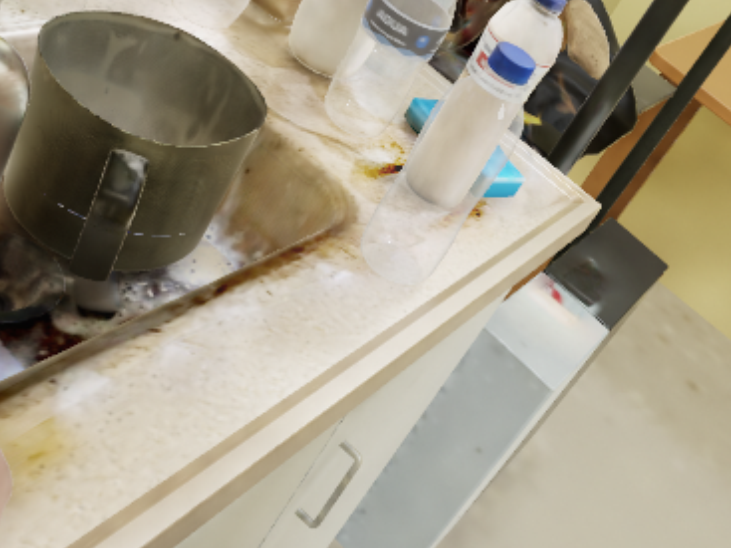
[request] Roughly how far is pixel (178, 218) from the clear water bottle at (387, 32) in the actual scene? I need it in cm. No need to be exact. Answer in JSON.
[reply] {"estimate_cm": 24}
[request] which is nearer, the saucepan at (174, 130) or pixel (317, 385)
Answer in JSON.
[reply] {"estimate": "pixel (317, 385)"}
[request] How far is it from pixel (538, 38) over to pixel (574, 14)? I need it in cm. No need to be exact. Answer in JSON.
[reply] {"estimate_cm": 41}
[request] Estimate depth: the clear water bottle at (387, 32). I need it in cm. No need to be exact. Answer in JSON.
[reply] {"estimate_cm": 88}
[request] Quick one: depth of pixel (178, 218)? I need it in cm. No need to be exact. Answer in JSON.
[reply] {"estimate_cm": 82}
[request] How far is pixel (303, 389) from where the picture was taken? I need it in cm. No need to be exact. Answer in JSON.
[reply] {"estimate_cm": 68}
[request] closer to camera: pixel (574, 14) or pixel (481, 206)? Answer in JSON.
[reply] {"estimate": "pixel (481, 206)"}
